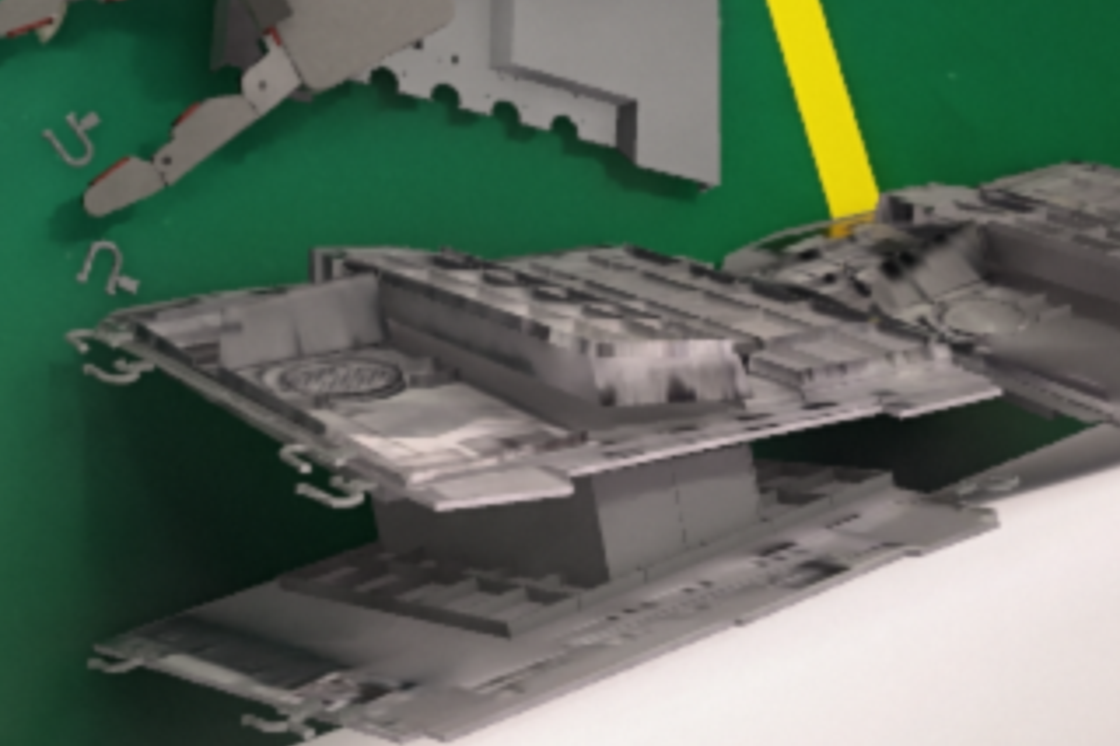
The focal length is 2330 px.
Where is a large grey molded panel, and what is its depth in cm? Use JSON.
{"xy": [411, 355], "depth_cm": 139.4}
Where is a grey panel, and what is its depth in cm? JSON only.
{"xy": [467, 656], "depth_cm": 124.5}
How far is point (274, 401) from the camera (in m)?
1.291
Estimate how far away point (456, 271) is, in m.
1.434
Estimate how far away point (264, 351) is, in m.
1.361
